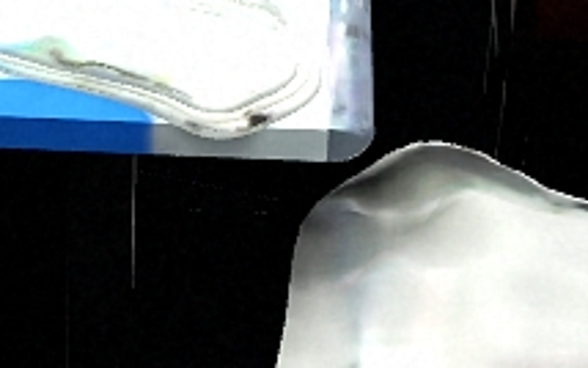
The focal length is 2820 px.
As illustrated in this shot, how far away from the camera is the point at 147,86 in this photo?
280.4cm

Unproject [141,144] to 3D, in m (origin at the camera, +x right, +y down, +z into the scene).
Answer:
(-0.152, -0.040, 2.802)

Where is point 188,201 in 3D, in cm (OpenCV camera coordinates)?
(-14.0, 2.4, 372.8)

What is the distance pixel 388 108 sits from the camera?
4068 mm

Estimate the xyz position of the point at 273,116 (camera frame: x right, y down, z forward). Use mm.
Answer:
(-20, -67, 2793)

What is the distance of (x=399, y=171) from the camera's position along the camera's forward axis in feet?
10.005

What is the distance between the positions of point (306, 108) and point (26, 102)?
27.9 cm

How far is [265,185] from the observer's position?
3913mm

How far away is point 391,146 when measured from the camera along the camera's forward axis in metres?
3.997

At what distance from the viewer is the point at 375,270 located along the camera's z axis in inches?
112.83

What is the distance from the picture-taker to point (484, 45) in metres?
4.204

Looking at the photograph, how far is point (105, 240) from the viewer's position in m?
2.996

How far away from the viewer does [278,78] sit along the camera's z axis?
281.7 cm
